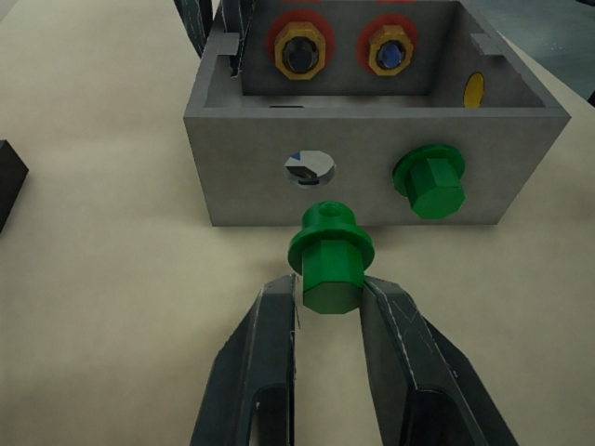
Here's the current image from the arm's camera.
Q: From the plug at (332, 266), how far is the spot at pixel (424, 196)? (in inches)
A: 1.9 in
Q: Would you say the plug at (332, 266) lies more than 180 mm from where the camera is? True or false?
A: false
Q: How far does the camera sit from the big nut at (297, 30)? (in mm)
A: 183 mm
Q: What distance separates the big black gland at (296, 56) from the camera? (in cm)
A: 18.7 cm
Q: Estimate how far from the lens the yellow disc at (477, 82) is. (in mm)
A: 166 mm
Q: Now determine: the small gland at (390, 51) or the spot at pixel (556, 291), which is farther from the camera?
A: the small gland at (390, 51)
